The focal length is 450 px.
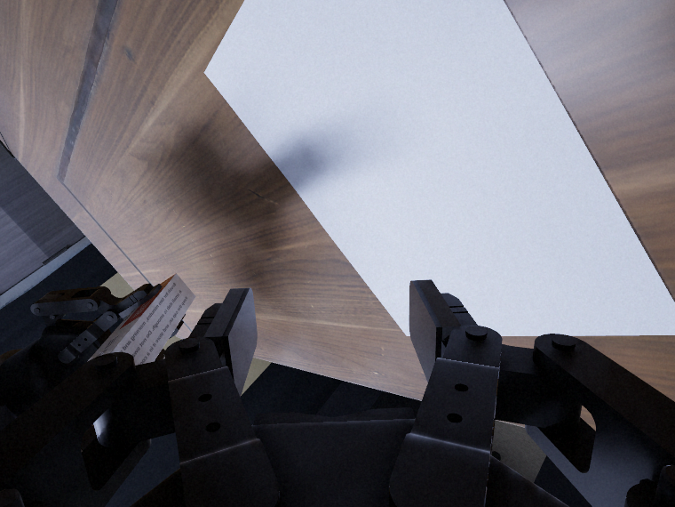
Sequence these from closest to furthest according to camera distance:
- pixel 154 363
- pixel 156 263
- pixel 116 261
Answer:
pixel 154 363, pixel 156 263, pixel 116 261

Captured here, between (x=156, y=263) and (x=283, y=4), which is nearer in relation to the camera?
(x=283, y=4)

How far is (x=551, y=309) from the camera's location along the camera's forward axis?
0.919 ft

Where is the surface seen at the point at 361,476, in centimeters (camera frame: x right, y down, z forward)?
(0.4, 3.6, 7.1)

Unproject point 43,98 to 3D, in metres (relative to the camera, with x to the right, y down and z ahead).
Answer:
(-0.419, -0.220, 0.631)

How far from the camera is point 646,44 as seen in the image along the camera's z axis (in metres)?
0.169

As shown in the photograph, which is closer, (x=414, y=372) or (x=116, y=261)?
(x=414, y=372)

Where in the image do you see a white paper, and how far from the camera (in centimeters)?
(460,97), 22.6 centimeters

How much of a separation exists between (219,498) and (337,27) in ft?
0.795

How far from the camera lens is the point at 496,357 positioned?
4.01 inches

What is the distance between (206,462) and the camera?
0.210 ft

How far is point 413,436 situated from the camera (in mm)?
68

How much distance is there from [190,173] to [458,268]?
31.3 cm

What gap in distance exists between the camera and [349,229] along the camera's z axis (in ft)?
1.181

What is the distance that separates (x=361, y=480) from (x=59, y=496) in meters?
0.058

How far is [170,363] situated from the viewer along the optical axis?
4.09 inches

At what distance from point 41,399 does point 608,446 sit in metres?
0.113

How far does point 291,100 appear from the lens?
1.000 ft
